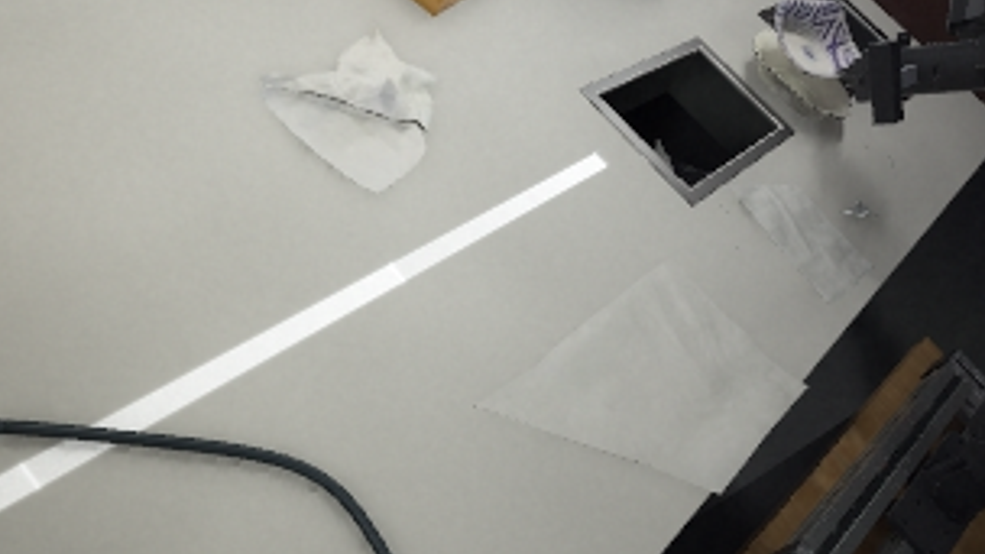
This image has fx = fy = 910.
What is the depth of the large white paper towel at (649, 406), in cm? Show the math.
Real size ≈ 18.2 cm
Edges: (573, 333), (728, 481)
Size in the image = √((728 − 573)² + (481 − 333)²) = 214 px
Distance from the camera = focal length × real size / size in the image = 910 × 18.2 / 214 = 77.4 cm
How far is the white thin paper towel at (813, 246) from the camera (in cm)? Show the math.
Real size ≈ 16.2 cm
Edges: (755, 185), (853, 288)
Size in the image = √((853 − 755)² + (288 − 185)²) = 142 px
Distance from the camera = focal length × real size / size in the image = 910 × 16.2 / 142 = 103.8 cm
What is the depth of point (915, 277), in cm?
280.9
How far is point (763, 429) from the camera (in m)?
0.835
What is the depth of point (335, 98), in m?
0.834
